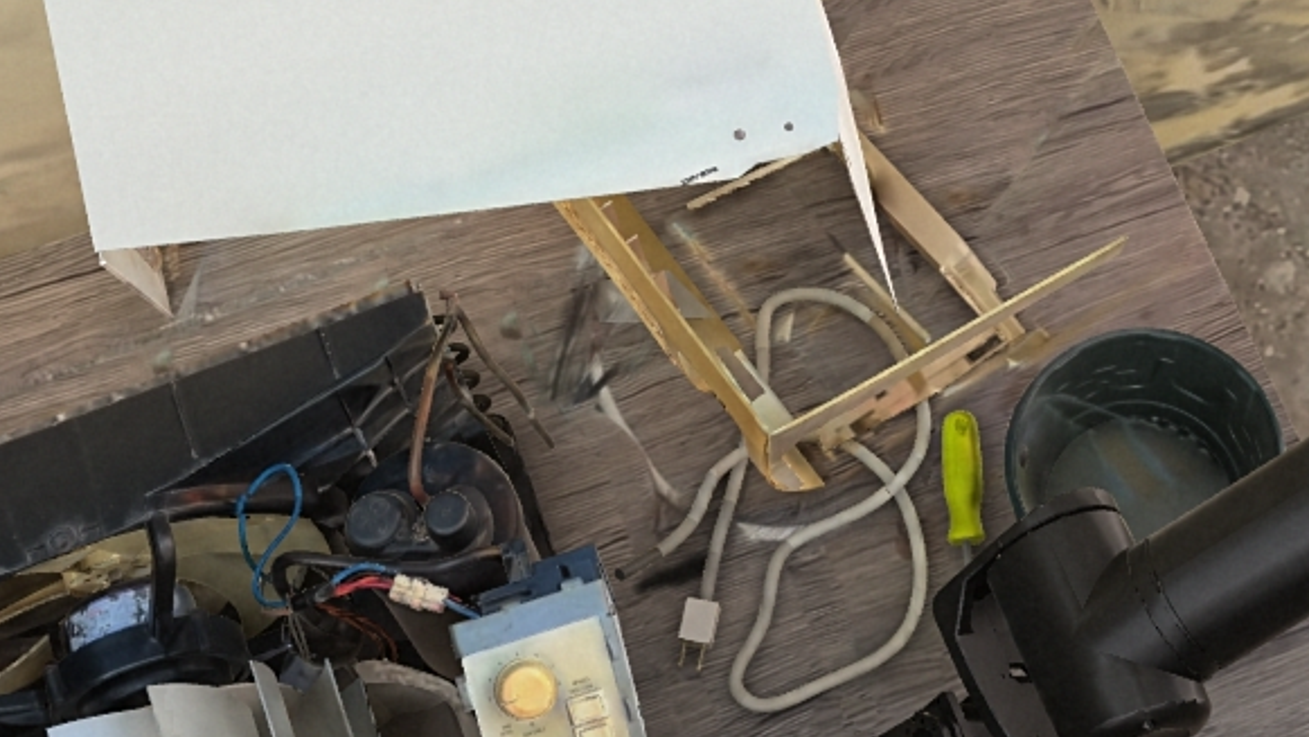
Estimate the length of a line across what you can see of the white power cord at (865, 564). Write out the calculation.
True size: about 9.5 cm
Edges: (789, 536), (925, 587)
Size in pixels = sqrt((925 - 789)^2 + (587 - 536)^2) = 145 px
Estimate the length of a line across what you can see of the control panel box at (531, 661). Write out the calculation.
True size: about 9.1 cm
Edges: (457, 686), (621, 631)
Size in pixels = sqrt((621 - 457)^2 + (686 - 631)^2) = 173 px
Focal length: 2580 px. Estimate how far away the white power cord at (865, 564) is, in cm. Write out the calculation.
Depth = focal length * true size / size in pixels = 2580 * 9.5 / 145 = 169.0 cm
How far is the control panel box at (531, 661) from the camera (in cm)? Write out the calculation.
Depth = focal length * true size / size in pixels = 2580 * 9.1 / 173 = 135.7 cm
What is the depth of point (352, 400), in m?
1.466
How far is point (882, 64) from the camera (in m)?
1.840
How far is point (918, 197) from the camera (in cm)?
178.0
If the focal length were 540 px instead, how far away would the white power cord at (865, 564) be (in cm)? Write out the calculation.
Depth = focal length * true size / size in pixels = 540 * 9.5 / 145 = 35.4 cm
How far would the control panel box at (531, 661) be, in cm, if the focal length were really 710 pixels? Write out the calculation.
Depth = focal length * true size / size in pixels = 710 * 9.1 / 173 = 37.3 cm
